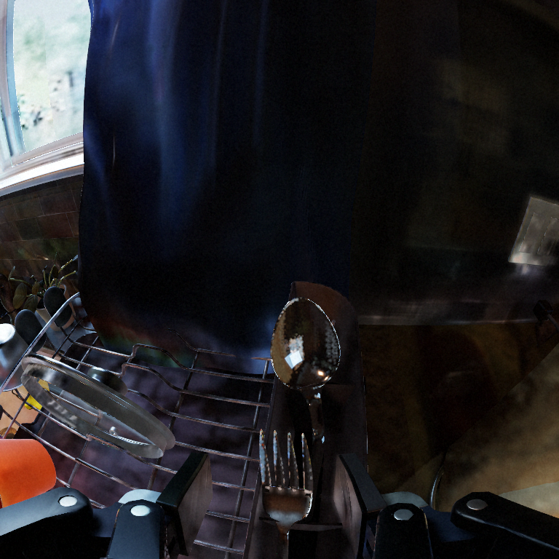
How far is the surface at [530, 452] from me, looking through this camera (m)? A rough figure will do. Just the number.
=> 0.11
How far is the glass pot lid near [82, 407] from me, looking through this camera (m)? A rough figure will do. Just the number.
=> 0.21
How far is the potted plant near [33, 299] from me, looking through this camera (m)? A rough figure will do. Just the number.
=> 0.35
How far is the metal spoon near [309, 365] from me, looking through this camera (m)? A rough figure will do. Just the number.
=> 0.19
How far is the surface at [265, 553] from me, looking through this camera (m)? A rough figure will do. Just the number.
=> 0.11
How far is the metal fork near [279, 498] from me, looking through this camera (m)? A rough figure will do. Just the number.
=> 0.12
